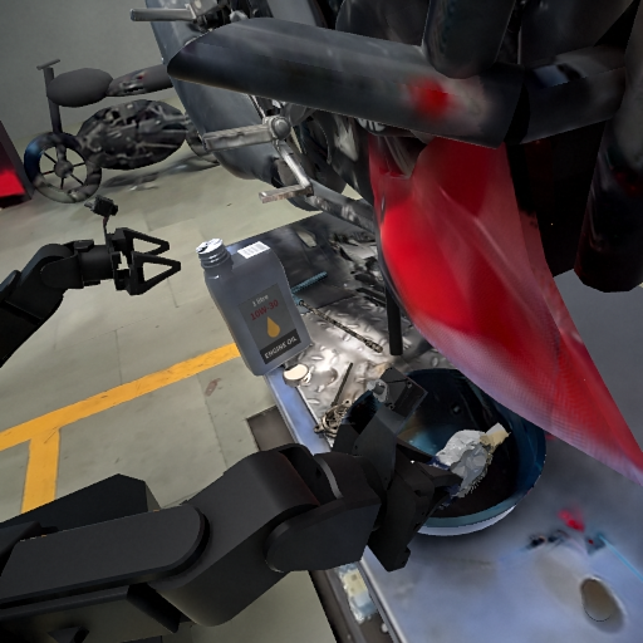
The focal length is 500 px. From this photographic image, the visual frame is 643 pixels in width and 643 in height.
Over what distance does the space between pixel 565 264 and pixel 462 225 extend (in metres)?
0.10

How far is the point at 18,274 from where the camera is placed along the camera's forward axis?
2.496 ft

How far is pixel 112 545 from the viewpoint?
0.32 m

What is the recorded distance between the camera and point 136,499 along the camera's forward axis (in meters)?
1.17

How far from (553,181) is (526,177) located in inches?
1.86

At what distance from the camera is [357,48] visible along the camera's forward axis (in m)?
0.26

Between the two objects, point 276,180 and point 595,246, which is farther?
point 276,180

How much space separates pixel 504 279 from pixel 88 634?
0.37 metres

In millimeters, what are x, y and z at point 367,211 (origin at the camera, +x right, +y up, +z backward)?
(57, 138, -633)

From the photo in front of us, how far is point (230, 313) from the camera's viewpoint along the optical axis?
2.443ft

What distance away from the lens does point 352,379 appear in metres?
0.77

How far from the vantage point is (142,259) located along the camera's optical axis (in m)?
0.77

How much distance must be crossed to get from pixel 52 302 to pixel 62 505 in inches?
25.99

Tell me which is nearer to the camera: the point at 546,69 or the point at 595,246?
the point at 546,69

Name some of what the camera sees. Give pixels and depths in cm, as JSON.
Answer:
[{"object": "round disc", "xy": [300, 374], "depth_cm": 78.5}, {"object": "grey oil bottle", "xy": [256, 304], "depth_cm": 75.9}]

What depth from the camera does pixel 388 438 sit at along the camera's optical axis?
36.8 cm

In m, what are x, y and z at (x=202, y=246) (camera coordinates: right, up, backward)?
(-0.169, 0.106, -0.719)

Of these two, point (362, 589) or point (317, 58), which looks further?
point (362, 589)
